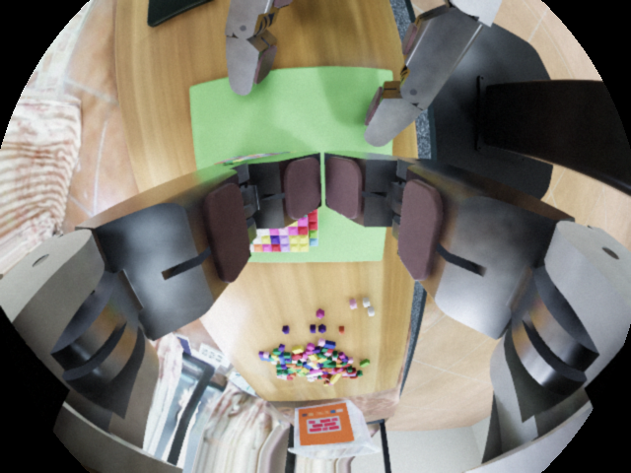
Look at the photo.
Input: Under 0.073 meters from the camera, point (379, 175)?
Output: no
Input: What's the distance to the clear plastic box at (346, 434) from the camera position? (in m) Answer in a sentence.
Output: From where the picture was taken, the clear plastic box at (346, 434) is about 0.352 meters away.
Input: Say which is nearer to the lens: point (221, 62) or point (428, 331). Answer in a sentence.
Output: Of point (221, 62) and point (428, 331), the lower depth value goes to point (221, 62).
